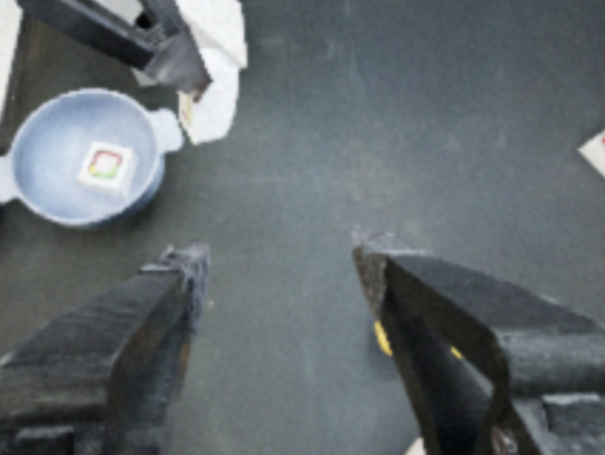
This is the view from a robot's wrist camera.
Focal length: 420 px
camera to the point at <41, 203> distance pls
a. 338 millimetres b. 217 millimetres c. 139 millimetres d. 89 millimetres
a
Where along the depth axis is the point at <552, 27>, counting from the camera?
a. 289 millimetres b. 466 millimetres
b
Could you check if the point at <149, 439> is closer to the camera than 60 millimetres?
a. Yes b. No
b
